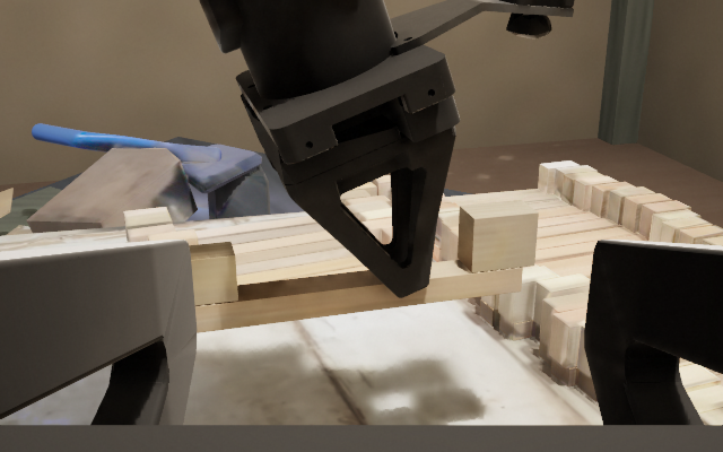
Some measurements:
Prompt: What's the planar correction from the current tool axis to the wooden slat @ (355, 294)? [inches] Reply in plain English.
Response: The in-plane displacement from the gripper axis to the wooden slat @ (355, 294) amounts to 0.2 inches to the left and 4.4 inches down.

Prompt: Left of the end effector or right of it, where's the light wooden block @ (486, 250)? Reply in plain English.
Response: Confirmed: right.

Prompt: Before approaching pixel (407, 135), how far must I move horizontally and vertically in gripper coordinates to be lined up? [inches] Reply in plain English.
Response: To center pixel (407, 135) on the tool axis, the gripper moves 0.5 inches to the right and 1.5 inches down.

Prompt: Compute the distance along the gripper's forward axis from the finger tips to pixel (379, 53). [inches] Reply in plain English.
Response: I'd say 8.2 inches.

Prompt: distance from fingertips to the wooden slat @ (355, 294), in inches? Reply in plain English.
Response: I estimate 9.7 inches.

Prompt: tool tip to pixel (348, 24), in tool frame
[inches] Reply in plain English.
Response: 0.3 inches to the left, 0.1 inches up and 8.0 inches forward from the fingertips.

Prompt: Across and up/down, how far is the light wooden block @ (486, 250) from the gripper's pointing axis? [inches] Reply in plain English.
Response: In the end effector's frame, pointing the fingers straight at the light wooden block @ (486, 250) calls for a shift of 2.0 inches to the right and 3.9 inches down.

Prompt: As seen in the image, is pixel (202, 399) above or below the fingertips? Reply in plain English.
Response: In the image, pixel (202, 399) is below the fingertips.

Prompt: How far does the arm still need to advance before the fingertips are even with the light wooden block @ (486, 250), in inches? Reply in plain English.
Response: Something like 9.3 inches.

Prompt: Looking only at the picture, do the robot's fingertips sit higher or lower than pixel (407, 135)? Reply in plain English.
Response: In the picture, the robot's fingertips appear lower than pixel (407, 135).

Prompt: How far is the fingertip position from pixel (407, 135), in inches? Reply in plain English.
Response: Close to 8.1 inches.

